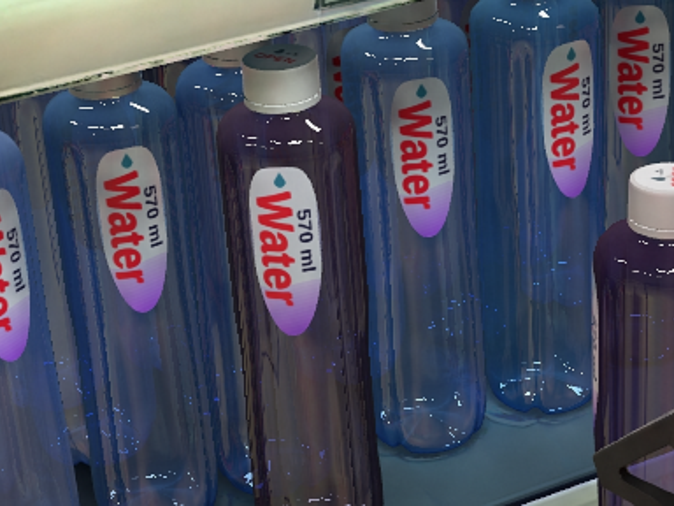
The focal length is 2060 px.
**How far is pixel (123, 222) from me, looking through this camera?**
Approximately 34.7in.

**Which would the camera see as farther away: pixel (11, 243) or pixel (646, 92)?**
Pixel (646, 92).

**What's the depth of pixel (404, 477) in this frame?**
Approximately 39.1in.

